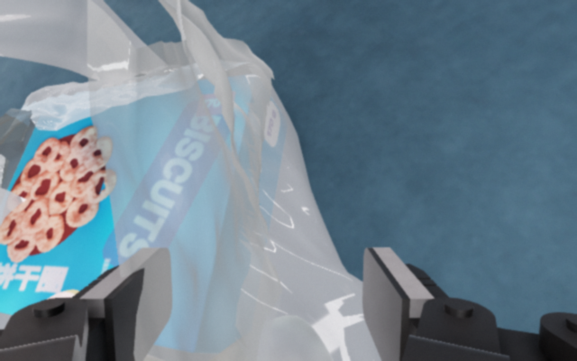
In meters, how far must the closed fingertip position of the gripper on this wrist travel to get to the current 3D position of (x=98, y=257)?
0.11

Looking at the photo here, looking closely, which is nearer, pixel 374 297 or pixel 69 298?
pixel 69 298

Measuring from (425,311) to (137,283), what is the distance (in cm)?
6.3

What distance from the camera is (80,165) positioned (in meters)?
0.22

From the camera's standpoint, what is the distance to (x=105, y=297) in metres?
0.08

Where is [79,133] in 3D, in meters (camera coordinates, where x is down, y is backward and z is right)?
(-0.028, -0.228, -0.122)

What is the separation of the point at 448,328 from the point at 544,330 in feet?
0.05

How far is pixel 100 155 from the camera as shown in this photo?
21.4cm

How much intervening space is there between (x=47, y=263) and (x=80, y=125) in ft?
0.27

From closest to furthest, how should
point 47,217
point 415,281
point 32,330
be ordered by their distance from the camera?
point 32,330, point 415,281, point 47,217

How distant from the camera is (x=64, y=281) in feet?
0.61

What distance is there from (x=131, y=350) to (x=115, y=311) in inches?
0.53

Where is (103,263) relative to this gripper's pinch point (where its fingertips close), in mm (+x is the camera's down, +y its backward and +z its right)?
(9, -69, -80)

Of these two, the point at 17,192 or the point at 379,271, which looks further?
the point at 17,192

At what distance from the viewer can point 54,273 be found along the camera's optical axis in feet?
0.63

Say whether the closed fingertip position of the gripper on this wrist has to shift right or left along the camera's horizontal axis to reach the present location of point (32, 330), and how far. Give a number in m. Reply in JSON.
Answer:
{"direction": "left", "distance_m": 0.036}

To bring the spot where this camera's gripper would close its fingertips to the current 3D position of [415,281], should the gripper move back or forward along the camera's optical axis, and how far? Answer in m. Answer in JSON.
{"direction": "back", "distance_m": 0.027}

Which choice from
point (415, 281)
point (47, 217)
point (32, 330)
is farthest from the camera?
point (47, 217)

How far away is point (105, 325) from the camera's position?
0.08 m

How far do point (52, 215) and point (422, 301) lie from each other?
0.660 feet

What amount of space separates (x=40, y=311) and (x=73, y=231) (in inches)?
5.76

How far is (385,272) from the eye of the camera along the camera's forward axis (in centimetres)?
9.2

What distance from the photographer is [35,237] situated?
206mm

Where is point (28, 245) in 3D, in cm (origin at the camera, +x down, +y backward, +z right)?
(3.4, -20.6, -13.8)

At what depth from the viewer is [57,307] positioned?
6.9 centimetres

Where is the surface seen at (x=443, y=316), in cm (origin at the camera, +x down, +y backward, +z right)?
(2.4, -6.9, 2.7)
